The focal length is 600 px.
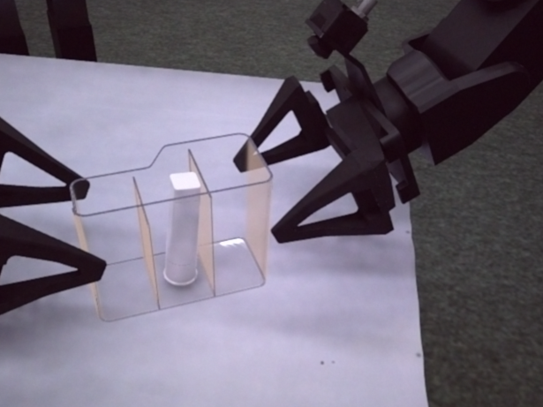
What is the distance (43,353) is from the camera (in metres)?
0.39

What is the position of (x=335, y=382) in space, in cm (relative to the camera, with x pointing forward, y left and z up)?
(38.7, -4.1, -11.6)

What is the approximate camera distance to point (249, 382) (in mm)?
384

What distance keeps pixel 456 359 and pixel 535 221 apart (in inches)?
20.22

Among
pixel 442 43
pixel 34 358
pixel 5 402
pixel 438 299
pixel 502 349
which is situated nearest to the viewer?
pixel 5 402

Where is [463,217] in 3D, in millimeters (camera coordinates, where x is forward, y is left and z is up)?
(1496, -475, -35)

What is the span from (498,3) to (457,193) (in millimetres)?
1230

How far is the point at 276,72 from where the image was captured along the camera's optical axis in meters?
2.06

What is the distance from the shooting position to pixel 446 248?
1.41m

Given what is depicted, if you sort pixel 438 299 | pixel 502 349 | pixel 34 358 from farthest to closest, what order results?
1. pixel 438 299
2. pixel 502 349
3. pixel 34 358

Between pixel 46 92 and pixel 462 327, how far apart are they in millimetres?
929

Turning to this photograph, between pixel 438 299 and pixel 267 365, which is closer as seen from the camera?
pixel 267 365

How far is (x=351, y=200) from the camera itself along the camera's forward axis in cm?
53.4

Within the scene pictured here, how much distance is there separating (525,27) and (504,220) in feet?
3.91

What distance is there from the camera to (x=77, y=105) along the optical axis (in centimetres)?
64.2

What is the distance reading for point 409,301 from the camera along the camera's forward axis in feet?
1.46

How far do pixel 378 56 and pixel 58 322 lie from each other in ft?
6.40

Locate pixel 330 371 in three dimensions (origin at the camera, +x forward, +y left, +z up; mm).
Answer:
(394, -39, -110)

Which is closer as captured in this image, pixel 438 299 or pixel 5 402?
pixel 5 402

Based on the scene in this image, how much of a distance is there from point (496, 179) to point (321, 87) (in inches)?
42.59

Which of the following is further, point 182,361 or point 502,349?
point 502,349

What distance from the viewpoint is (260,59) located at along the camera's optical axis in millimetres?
2130

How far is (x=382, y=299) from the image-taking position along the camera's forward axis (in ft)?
1.46
